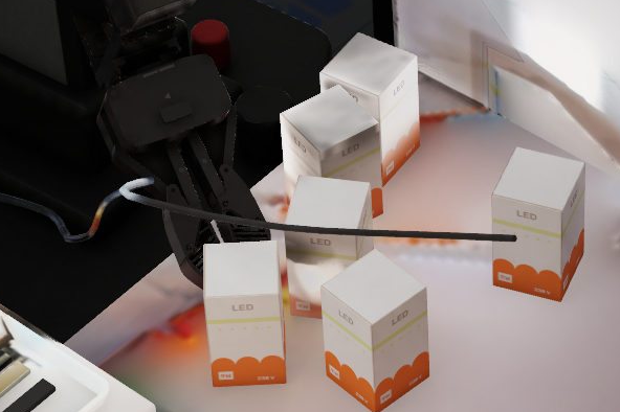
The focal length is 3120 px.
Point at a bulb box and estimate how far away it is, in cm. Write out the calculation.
Pixel: (550, 213)
Endpoints: (536, 295), (539, 151)
Apparent span = sqrt((539 - 536)**2 + (295 - 151)**2) = 144 px
Physical span ~ 10.0 cm
Depth = focal length * physical span / apparent span = 3120 * 10.0 / 144 = 216.7 cm
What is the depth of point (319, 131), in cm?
211.2
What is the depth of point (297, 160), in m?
2.136
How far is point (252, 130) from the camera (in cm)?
280.4
